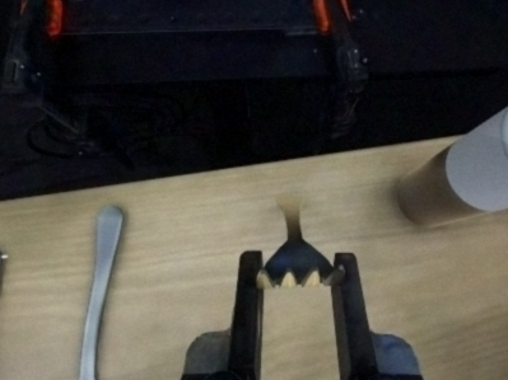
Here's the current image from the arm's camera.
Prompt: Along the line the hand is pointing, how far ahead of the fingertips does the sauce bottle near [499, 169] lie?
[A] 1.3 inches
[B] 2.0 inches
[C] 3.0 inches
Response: [B]

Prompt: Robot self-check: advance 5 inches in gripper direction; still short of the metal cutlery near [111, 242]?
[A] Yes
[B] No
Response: [B]

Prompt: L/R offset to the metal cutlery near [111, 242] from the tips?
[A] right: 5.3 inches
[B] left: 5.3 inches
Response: [B]

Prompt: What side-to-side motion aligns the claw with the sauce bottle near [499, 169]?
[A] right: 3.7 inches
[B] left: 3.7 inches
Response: [A]

